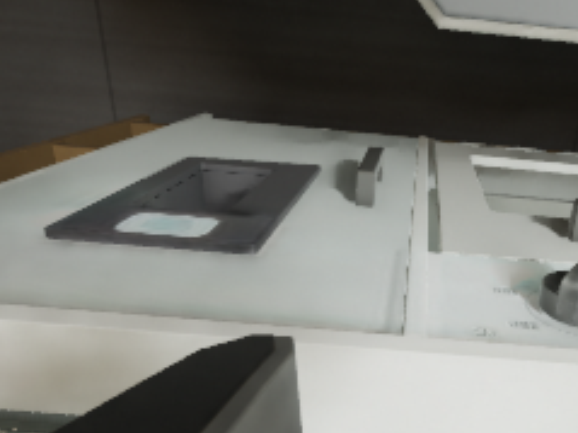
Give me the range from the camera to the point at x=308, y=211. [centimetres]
37.0

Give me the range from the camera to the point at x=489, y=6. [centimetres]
25.1

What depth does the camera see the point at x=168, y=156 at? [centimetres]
51.4

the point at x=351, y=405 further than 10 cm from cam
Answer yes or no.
Yes

